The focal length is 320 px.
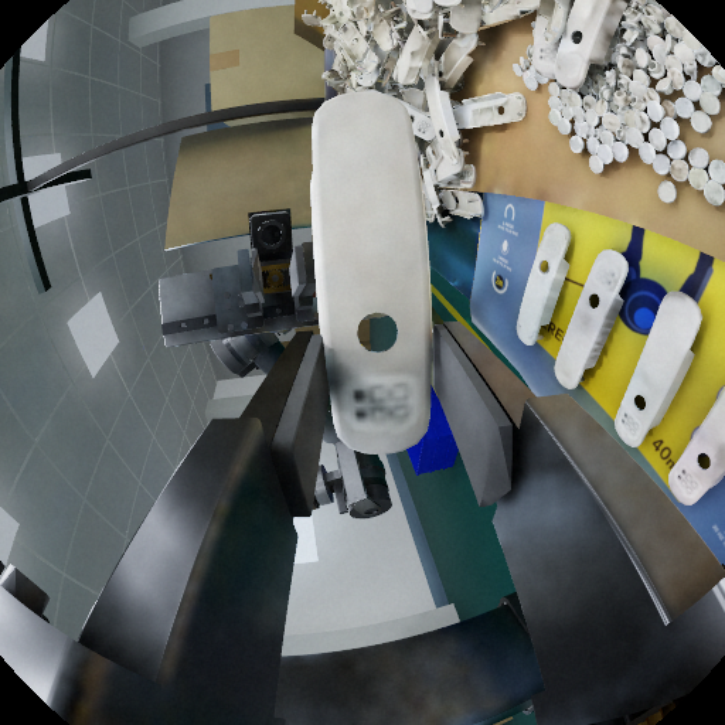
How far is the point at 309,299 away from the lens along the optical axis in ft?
0.50

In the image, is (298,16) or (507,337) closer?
(507,337)

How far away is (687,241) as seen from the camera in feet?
0.28

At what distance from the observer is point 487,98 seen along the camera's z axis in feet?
0.61

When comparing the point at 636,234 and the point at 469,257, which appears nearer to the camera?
the point at 636,234

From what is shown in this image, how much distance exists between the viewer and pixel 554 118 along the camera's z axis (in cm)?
13.4

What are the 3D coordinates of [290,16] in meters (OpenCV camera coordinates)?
(-0.163, -0.790, 0.410)

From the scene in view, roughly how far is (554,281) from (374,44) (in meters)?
0.30

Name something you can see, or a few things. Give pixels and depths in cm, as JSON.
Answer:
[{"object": "white elongated plastic casing", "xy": [353, 211], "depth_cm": 6.3}]

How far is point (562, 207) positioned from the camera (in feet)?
0.56

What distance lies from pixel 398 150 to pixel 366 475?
0.51m

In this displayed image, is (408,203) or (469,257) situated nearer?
(408,203)

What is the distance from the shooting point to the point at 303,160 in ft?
1.35

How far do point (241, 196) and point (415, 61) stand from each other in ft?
0.98

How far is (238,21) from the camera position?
0.39 m

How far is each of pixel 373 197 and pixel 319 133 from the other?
0.02 meters

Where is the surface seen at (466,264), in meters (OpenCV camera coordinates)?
(0.113, -0.106, 0.324)

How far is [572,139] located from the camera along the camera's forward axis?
128 millimetres
